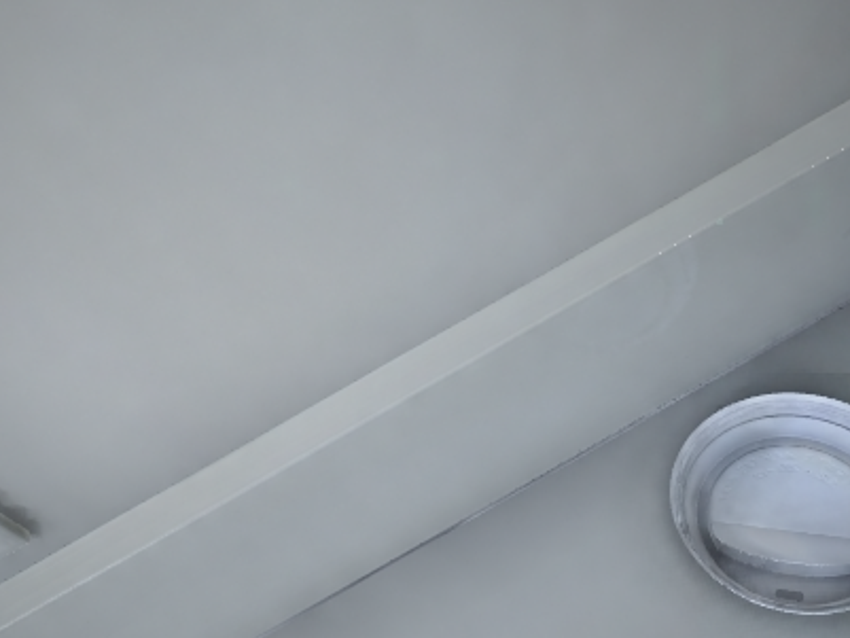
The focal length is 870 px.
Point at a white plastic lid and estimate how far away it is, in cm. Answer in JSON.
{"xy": [755, 516], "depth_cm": 35.7}
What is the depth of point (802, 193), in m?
0.328
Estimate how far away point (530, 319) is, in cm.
32.1
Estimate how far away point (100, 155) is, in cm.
22.8
